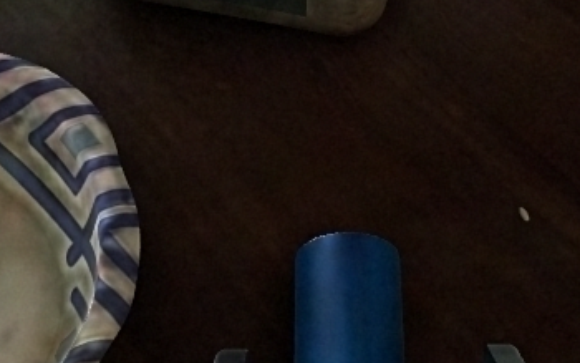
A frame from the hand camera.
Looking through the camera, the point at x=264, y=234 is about 0.282 m away.
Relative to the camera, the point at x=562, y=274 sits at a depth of 0.273 m.
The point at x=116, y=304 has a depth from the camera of 0.230 m.
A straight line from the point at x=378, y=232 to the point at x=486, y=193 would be 0.037 m long.
